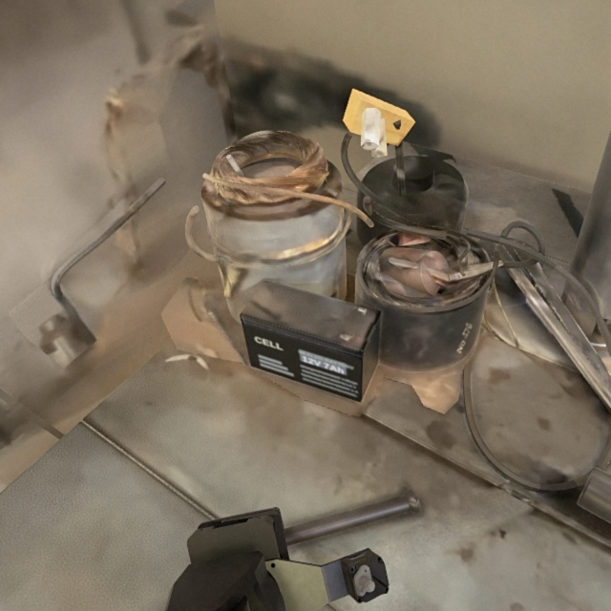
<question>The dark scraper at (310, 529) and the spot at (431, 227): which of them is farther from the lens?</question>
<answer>The spot at (431, 227) is the more distant one.</answer>
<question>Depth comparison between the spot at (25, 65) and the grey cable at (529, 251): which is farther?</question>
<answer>The spot at (25, 65) is farther.</answer>
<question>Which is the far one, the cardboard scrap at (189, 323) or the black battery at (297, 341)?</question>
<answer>The cardboard scrap.</answer>
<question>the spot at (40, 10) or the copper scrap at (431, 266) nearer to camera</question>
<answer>It's the copper scrap at (431, 266).</answer>
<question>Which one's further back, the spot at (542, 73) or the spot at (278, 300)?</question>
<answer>The spot at (542, 73).</answer>
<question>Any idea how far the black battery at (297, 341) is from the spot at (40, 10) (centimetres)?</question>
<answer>About 81.1 cm apart.</answer>
